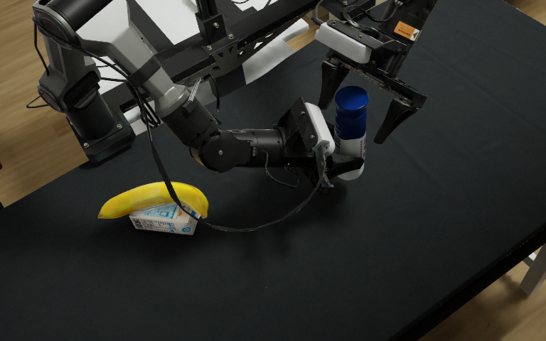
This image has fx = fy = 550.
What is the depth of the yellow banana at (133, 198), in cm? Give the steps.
Physical size ~ 3.7 cm
Opposite edges: (131, 189), (136, 210)
Size in the image = sqrt((136 - 131)**2 + (210 - 189)**2) = 22 px
Depth = focal length * physical size / size in the image = 550 * 3.7 / 22 = 92.5 cm
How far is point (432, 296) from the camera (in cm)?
82.1
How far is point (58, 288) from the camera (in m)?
0.900
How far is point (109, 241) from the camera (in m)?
0.943
